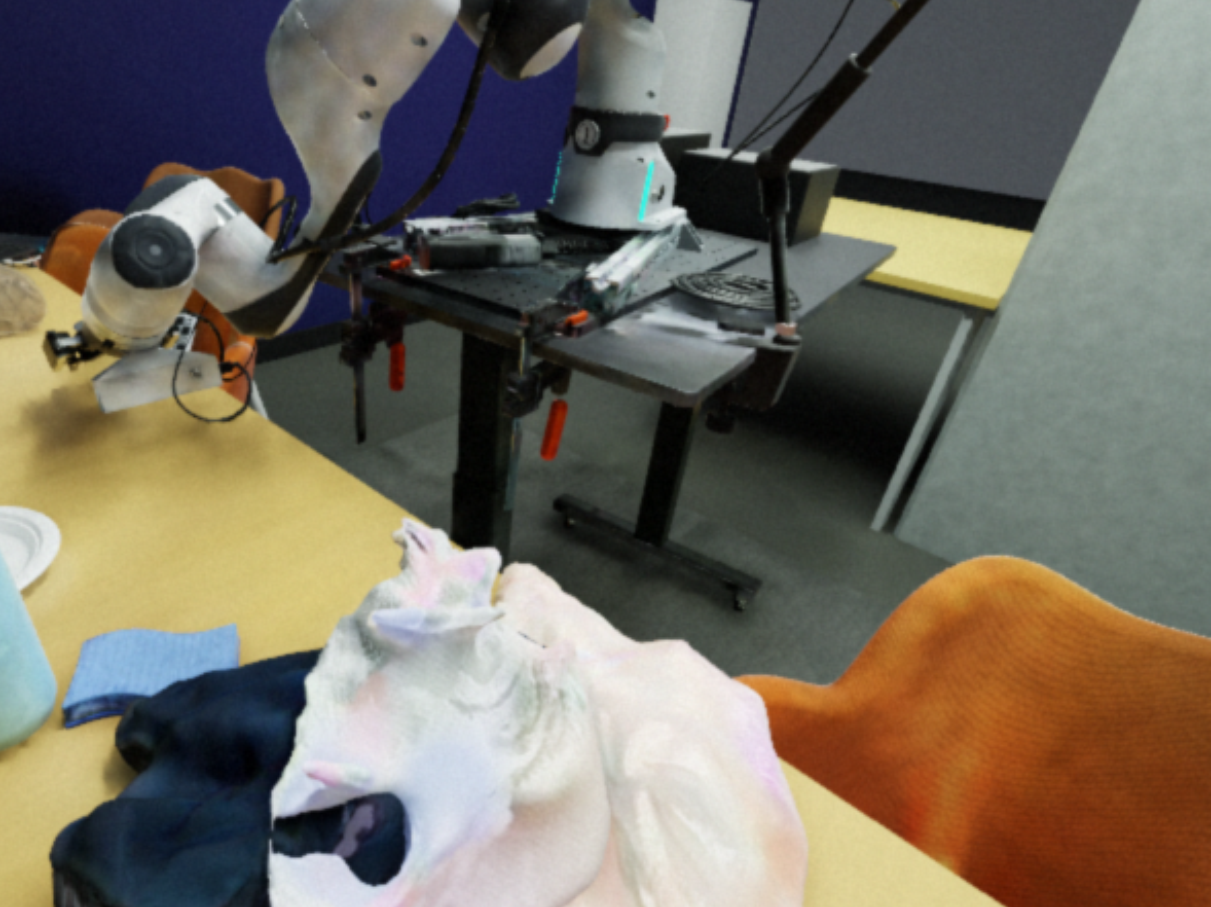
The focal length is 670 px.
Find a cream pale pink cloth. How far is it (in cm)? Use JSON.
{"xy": [679, 803], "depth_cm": 39.9}
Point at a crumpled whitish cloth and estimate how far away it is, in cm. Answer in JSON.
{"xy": [428, 673], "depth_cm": 40.1}
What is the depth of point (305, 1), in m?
0.54
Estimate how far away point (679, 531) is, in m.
2.01
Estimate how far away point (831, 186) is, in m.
1.28
